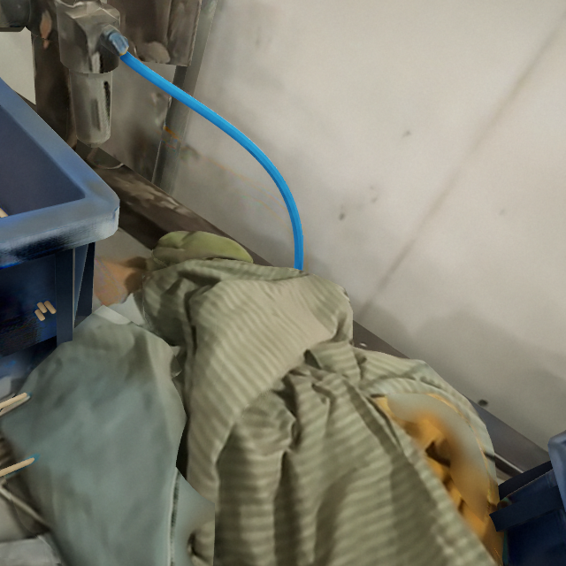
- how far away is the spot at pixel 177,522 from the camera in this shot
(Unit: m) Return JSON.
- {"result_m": 0.266}
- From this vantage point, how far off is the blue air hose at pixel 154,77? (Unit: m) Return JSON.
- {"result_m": 0.379}
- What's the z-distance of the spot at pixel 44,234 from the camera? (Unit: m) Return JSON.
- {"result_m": 0.259}
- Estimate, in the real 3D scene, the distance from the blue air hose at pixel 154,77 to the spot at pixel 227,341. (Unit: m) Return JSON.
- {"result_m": 0.222}
